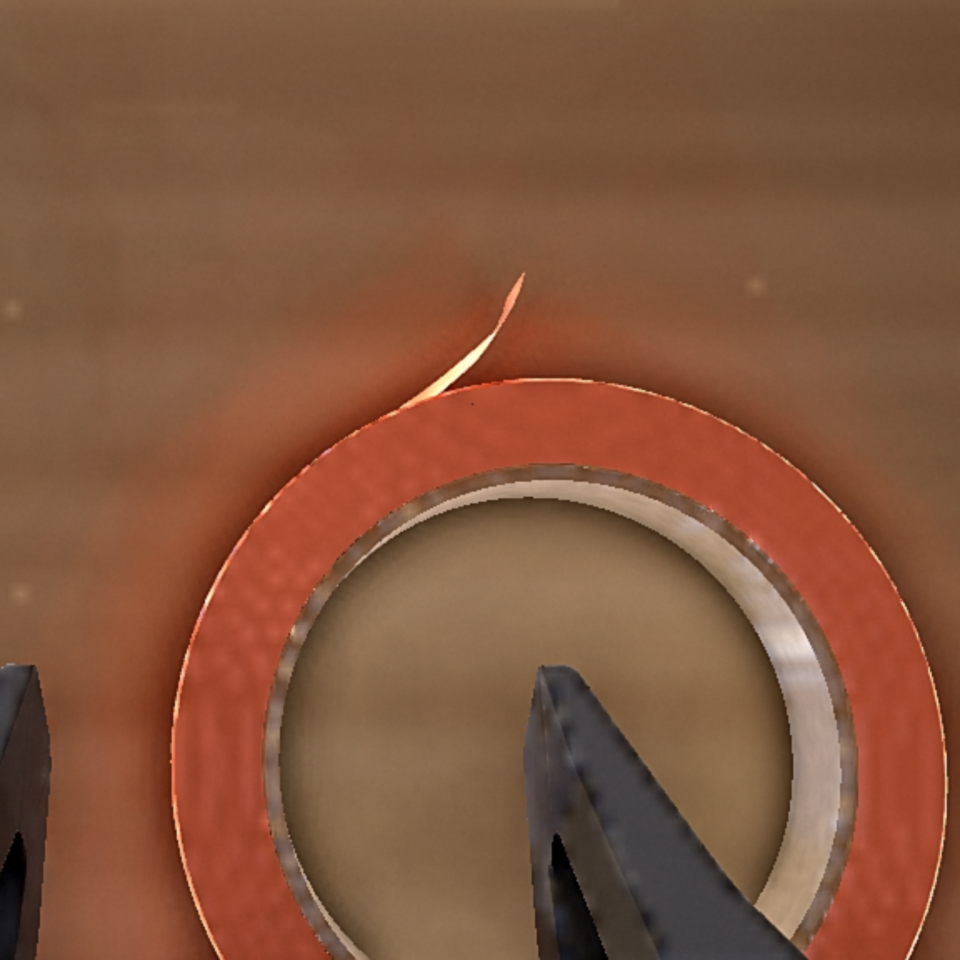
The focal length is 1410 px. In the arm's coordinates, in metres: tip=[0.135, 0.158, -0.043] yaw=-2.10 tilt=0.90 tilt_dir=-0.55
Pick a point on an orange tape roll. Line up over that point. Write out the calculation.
Orange tape roll: at (844, 900)
Spot straight below the gripper: (279, 703)
Error right in the picture ≈ 0.072 m
Error up in the picture ≈ -0.025 m
Picture right, in the arm's axes = (cos(yaw), sin(yaw)) = (cos(-2.10), sin(-2.10)) = (-0.505, -0.863)
Picture up, in the arm's axes = (-sin(yaw), cos(yaw)) = (0.863, -0.505)
Move = error right × picture right + error up × picture up = 0.072 × (-0.505, -0.863) + (-0.025) × (0.863, -0.505) = (-0.058, -0.050) m
New position = tip + move = (0.135, 0.158) + (-0.058, -0.050) = (0.077, 0.108) m
Length of the move = √((-0.058)² + (-0.050)²) = 0.077 m
Lined up already (within 0.02 m)? 0.077 ≥ 0.02, so no
